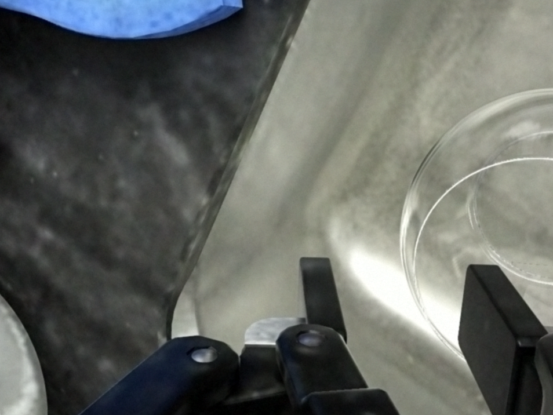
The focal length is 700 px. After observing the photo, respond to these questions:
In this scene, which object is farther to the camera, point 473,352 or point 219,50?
point 219,50

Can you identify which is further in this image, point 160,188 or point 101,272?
point 101,272

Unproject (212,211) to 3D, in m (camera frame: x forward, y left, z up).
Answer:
(0.258, 0.023, -0.001)

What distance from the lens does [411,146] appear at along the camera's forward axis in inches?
14.08

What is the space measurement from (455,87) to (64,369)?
0.733 ft

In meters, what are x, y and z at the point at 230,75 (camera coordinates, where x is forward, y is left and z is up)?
(0.231, 0.015, 0.043)

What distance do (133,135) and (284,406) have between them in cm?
16.0

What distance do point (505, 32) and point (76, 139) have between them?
199 millimetres

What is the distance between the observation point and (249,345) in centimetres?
13.0

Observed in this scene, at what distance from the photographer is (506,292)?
0.148 m

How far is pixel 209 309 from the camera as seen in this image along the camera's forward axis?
290 mm

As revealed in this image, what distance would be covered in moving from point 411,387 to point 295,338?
239 millimetres

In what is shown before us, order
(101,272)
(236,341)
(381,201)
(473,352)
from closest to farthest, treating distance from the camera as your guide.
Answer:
(473,352), (101,272), (236,341), (381,201)

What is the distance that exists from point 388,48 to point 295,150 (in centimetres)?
7.2

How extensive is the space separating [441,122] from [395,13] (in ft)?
0.226

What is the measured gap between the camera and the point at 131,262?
0.273 metres

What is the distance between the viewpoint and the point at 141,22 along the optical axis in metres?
0.205

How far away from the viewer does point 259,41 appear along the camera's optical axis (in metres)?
0.223

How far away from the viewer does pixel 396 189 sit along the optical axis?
36.8 centimetres

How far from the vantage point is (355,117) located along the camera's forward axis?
13.43 inches

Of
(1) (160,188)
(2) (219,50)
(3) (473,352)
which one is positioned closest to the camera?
(3) (473,352)

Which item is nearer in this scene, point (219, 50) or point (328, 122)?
point (219, 50)

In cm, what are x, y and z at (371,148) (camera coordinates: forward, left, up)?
(35.8, -4.8, 3.0)
